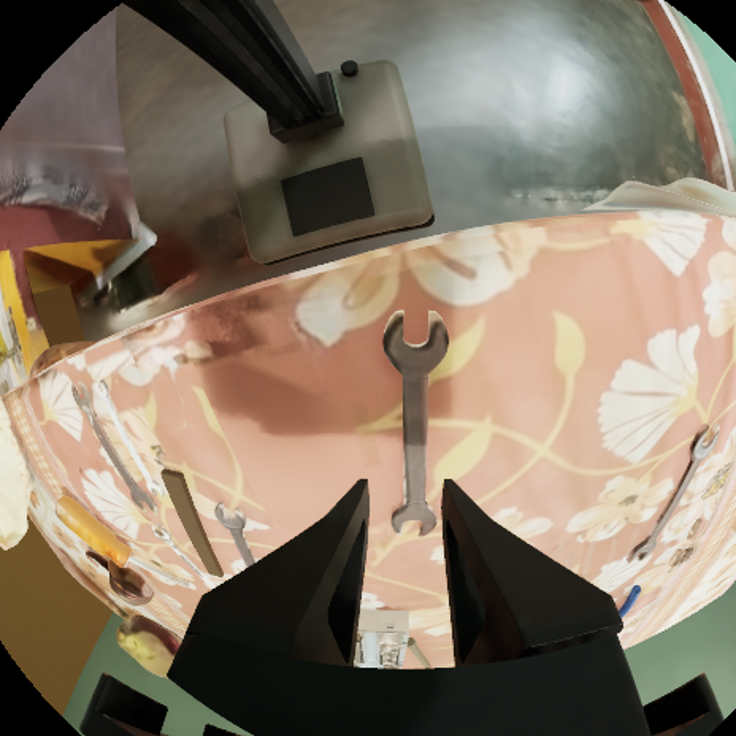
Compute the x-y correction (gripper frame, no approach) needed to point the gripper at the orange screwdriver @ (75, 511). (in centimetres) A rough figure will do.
left by 30 centimetres, then down by 10 centimetres
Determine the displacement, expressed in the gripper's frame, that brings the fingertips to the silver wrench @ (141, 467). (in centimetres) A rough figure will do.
left by 17 centimetres, then down by 3 centimetres, then forward by 3 centimetres
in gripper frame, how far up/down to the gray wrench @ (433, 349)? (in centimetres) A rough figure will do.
up by 4 centimetres
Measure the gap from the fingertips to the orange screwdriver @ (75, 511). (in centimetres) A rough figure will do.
32 centimetres
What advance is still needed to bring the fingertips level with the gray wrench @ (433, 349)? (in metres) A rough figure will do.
0.03 metres
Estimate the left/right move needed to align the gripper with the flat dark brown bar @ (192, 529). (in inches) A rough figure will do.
left by 6 inches
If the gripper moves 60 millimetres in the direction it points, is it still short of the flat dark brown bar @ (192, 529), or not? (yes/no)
no
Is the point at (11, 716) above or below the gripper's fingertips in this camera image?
below
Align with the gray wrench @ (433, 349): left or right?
right
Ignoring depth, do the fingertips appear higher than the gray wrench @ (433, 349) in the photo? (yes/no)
no
